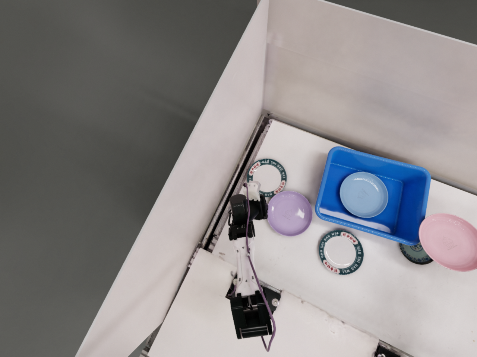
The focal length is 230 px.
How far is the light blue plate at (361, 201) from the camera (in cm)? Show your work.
True span ≈ 19.9 cm
Edges: (339, 194), (388, 194)
Span in the image = 388 - 339 = 49 px
Depth = focal length * true span / span in the image = 230 * 19.9 / 49 = 93.4 cm
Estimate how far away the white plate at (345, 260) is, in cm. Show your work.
True span ≈ 18.1 cm
Edges: (326, 267), (356, 237)
Span in the image = sqrt((356 - 326)^2 + (267 - 237)^2) = 42 px
Depth = focal length * true span / span in the image = 230 * 18.1 / 42 = 99.1 cm
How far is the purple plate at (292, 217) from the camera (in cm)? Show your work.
True span ≈ 19.8 cm
Edges: (289, 190), (289, 236)
Span in the image = 236 - 190 = 46 px
Depth = focal length * true span / span in the image = 230 * 19.8 / 46 = 99.0 cm
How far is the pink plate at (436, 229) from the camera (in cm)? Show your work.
True span ≈ 19.7 cm
Edges: (447, 213), (447, 268)
Span in the image = 268 - 213 = 55 px
Depth = focal length * true span / span in the image = 230 * 19.7 / 55 = 82.4 cm
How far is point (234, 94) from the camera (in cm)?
67.1
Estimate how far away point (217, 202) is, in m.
1.12
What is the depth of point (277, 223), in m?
1.03
